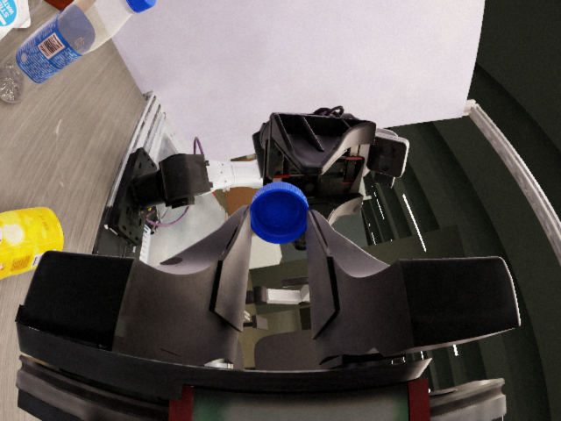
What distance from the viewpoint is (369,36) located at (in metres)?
0.57

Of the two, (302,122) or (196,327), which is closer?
(196,327)

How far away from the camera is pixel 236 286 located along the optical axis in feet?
0.34

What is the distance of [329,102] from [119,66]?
0.54 meters

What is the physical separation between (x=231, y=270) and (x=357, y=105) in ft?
2.50

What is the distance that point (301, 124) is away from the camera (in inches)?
8.85

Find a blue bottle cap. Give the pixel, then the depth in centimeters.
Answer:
(283, 214), 15.1 centimeters

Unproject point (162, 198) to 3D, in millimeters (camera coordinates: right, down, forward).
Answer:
(-209, -21, 465)

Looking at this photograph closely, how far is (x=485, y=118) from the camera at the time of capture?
72.7 centimetres

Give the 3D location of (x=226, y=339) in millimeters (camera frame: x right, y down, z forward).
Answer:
(-20, 48, 95)

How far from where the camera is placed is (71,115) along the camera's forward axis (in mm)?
343

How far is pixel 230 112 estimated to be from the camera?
727 millimetres

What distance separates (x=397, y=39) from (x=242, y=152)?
558 millimetres

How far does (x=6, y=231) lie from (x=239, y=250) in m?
0.25

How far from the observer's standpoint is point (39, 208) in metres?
0.23

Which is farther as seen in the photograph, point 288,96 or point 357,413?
point 288,96

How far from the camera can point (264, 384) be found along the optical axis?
0.082 feet

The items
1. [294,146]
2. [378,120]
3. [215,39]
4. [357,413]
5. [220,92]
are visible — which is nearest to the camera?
[357,413]

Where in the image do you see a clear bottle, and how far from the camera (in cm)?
(50, 38), 17.2 cm
